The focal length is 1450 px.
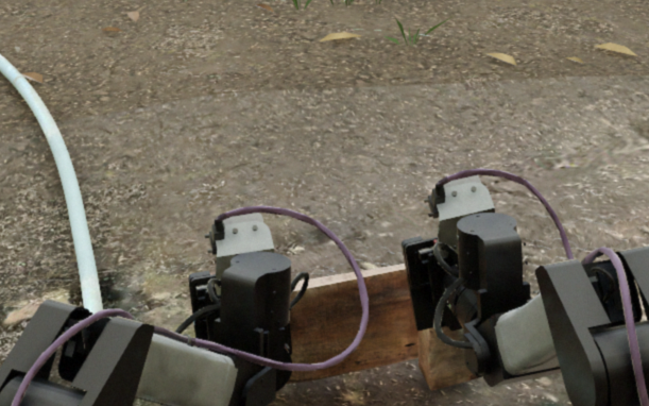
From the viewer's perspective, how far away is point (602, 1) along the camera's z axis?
117.10 inches

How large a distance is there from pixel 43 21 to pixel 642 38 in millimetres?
1193

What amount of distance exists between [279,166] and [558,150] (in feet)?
1.477

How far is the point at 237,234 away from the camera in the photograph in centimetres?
142.4

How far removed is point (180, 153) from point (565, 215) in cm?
61.9

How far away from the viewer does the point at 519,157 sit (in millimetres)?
2297

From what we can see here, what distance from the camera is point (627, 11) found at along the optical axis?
115.98 inches

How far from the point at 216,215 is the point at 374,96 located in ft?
1.626

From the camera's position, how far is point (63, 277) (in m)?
2.015

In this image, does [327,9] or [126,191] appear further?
[327,9]

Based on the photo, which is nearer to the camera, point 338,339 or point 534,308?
point 534,308

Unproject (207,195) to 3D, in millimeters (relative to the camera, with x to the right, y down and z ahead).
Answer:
(-175, -12, 2175)

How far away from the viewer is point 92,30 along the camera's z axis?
2.853m

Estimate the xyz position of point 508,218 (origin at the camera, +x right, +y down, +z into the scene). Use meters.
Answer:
(0.175, 0.015, 1.377)

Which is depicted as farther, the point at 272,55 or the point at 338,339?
the point at 272,55

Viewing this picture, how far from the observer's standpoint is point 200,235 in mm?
2074

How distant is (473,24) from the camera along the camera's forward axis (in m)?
2.803

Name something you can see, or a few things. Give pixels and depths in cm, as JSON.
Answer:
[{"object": "pale green hose", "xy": [21, 86], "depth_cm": 255.0}]
